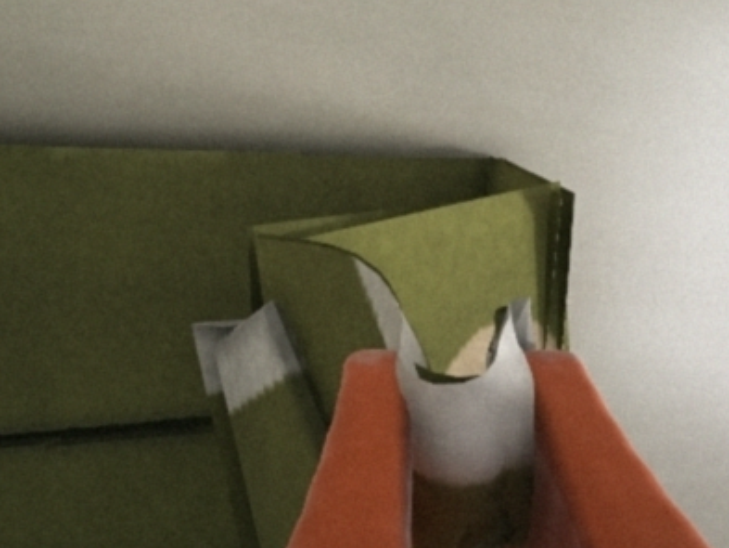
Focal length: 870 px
(1) Tell which is farther away: pixel (26,54) or pixel (375,537).
Solution: Pixel (26,54)
(2) From the camera, how far is pixel (242,134)?
Solution: Approx. 26.0 centimetres
(3) What's the distance to pixel (154,257) from the camera position?
Solution: Approx. 25.1 centimetres
(4) Now find how far pixel (601,500) is from pixel (154,257).
Solution: Approx. 19.4 centimetres
(5) Compare the depth of pixel (206,77) and pixel (420,511). Which is farther?
Solution: Pixel (206,77)
